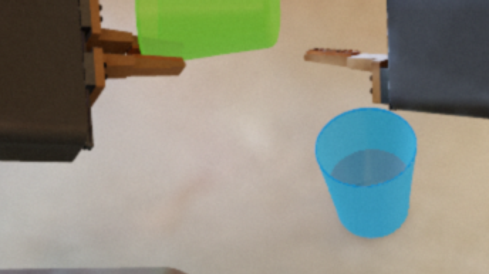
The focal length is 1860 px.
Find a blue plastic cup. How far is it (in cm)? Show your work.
Position in the image: (375, 175)
Endpoints: (366, 107), (366, 237)
Apparent size = 237 - 107 = 130 px
Real size ≈ 10.2 cm
Depth = focal length · real size / apparent size = 1860 · 10.2 / 130 = 145.9 cm
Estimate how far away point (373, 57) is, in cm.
118.0
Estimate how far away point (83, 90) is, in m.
1.141
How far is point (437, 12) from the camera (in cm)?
112.7
